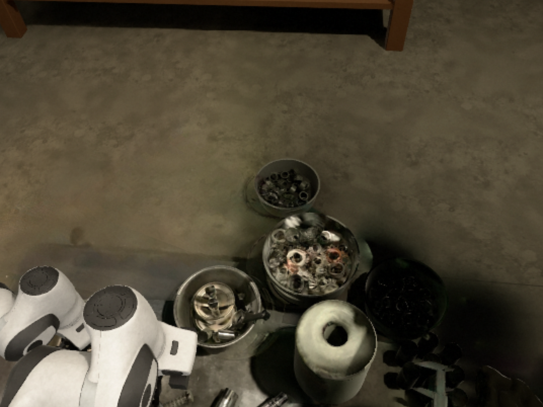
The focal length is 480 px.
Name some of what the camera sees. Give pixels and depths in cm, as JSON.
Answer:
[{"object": "large cylinder roll", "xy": [335, 344], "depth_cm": 113.7}, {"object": "dark round pan", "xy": [416, 266], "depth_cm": 129.8}]

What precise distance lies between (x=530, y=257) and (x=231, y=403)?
0.919m

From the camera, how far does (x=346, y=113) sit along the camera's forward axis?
1756 mm

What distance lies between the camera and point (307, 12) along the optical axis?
7.088ft

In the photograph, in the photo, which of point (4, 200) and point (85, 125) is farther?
point (85, 125)

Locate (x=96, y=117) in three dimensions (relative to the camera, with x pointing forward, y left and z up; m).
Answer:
(1.782, 0.657, 0.322)

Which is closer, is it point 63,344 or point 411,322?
point 63,344

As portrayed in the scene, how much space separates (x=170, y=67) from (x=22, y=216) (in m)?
0.834

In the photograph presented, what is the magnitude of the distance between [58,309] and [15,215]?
0.727 meters

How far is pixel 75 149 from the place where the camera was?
5.536ft

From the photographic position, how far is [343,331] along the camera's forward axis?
1.056 meters

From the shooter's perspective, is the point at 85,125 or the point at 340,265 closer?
the point at 340,265

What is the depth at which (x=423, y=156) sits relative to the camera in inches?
63.84

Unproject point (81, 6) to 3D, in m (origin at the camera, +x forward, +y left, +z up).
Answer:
(2.253, 0.909, 0.943)

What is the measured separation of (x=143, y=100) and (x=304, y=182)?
30.20 inches

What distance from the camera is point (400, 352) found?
1.160 metres

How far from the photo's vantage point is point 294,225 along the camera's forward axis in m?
1.395

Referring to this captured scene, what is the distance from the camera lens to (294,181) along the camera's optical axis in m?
1.508
